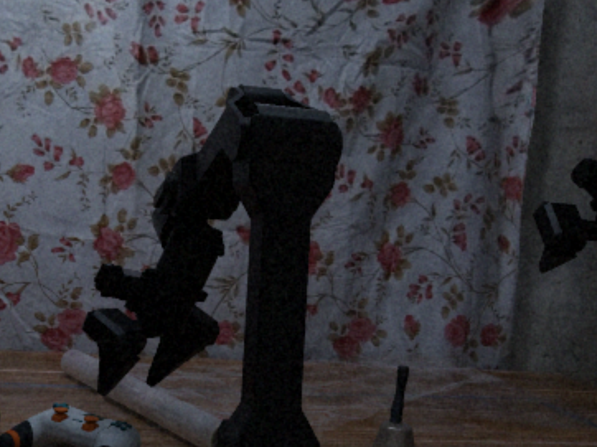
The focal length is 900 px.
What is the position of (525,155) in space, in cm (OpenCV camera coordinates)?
(47.5, -14.0, 202.3)

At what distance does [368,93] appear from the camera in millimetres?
1839

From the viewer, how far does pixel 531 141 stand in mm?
2187

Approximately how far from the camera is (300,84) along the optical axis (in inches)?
70.37

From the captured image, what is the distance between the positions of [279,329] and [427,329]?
1264 millimetres

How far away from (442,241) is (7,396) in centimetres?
99.7

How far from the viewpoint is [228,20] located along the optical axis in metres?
1.723

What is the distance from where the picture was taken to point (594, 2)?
2042 mm

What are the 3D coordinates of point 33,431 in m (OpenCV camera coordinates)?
(-0.311, 0.245, 1.014)

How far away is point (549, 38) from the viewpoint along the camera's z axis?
217.1 centimetres

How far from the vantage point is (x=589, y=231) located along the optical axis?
1.107 meters

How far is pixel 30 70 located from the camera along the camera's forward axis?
1.575 meters

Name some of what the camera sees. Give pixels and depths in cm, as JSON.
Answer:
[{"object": "bell", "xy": [388, 441], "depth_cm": 115.9}]

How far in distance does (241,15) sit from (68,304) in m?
0.635

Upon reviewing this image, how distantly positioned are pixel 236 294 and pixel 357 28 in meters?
0.573
